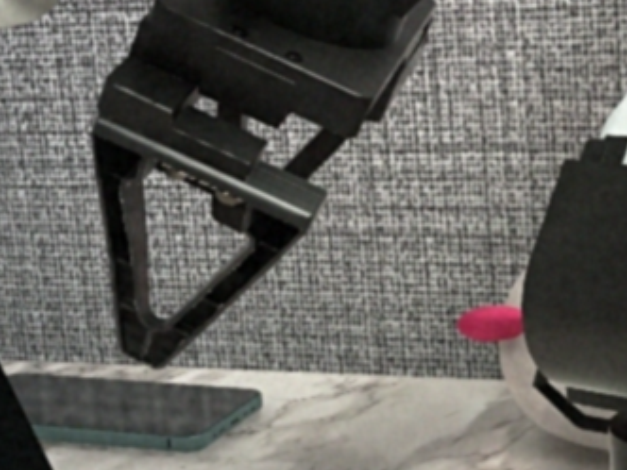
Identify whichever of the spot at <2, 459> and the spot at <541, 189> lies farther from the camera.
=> The spot at <541, 189>
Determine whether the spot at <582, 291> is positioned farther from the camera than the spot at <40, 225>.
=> No
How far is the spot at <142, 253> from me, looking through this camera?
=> Approximately 57.8 centimeters
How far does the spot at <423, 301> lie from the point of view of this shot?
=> Approximately 108.3 centimeters
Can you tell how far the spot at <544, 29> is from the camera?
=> Approximately 102.1 centimeters
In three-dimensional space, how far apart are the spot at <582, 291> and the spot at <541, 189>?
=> Approximately 38.8 centimeters
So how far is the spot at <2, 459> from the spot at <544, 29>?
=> Approximately 56.6 centimeters
